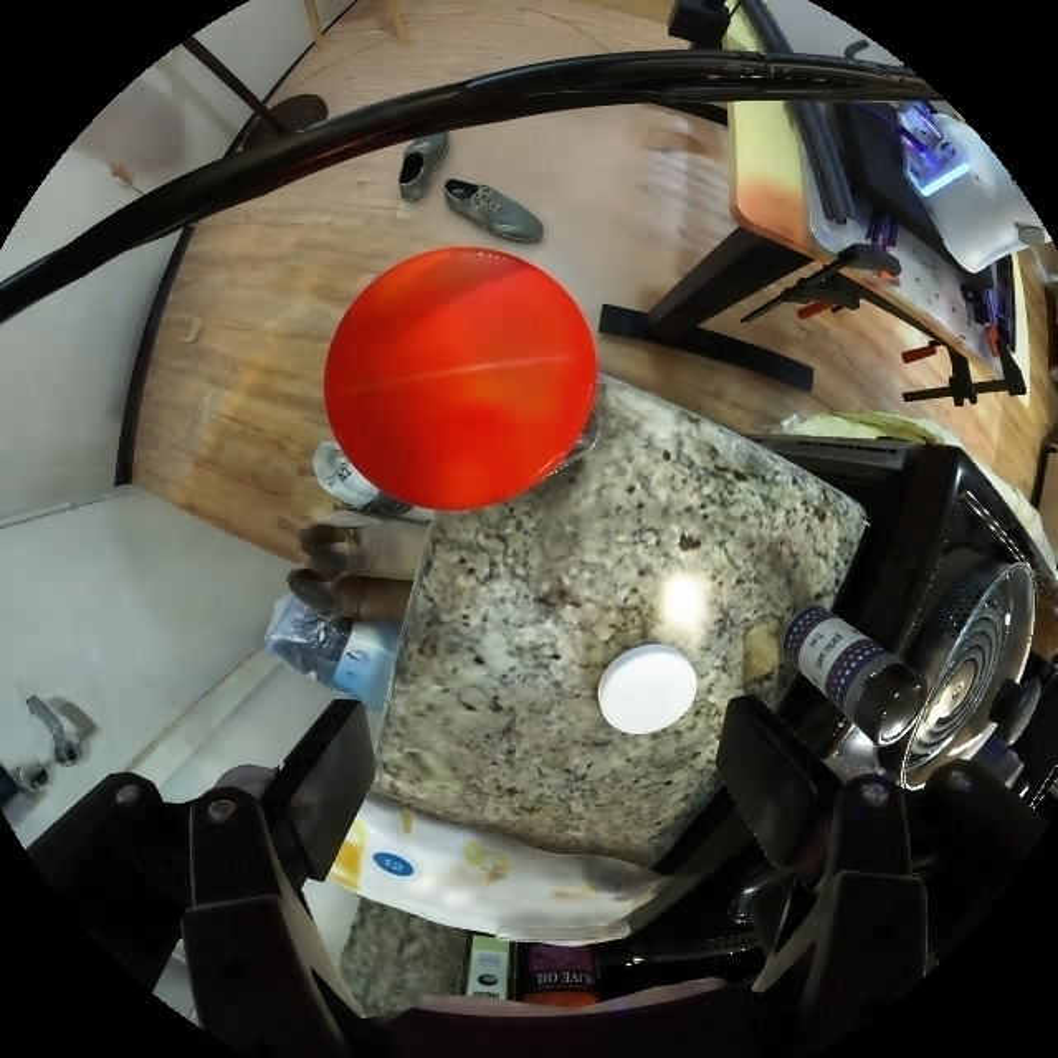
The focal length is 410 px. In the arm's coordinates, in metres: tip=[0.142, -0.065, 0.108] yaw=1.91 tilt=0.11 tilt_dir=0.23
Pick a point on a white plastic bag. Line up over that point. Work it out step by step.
White plastic bag: at (569, 890)
Where the gripper would land: (539, 558)
Error right in the picture ≈ 0.027 m
Error up in the picture ≈ -0.273 m
Picture right, in the arm's axes = (cos(yaw), sin(yaw)) = (cos(1.91), sin(1.91)) = (-0.333, 0.943)
Picture up, in the arm's axes = (-sin(yaw), cos(yaw)) = (-0.943, -0.333)
Move = error right * picture right + error up * picture up = 0.027 * (-0.333, 0.943) + (-0.273) * (-0.943, -0.333) = (0.248, 0.116) m
Goal = tip + move = (0.142, -0.065) + (0.248, 0.116) = (0.390, 0.051) m
Length of the move = sqrt(0.248^2 + 0.116^2) = 0.274 m
Lined up to begin with (within 0.02 m)? 0.274 >= 0.02, so no
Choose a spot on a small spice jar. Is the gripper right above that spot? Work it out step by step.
Small spice jar: at (829, 648)
Where the gripper would land: (539, 558)
Error right in the picture ≈ 0.173 m
Error up in the picture ≈ -0.045 m
Picture right, in the arm's axes = (cos(yaw), sin(yaw)) = (cos(1.91), sin(1.91)) = (-0.333, 0.943)
Picture up, in the arm's axes = (-sin(yaw), cos(yaw)) = (-0.943, -0.333)
Move = error right * picture right + error up * picture up = 0.173 * (-0.333, 0.943) + (-0.045) * (-0.943, -0.333) = (-0.015, 0.178) m
Goal = tip + move = (0.142, -0.065) + (-0.015, 0.178) = (0.127, 0.113) m
Length of the move = sqrt((-0.015)^2 + 0.178^2) = 0.179 m
Lined up (within 0.02 m)? 0.179 >= 0.02, so no
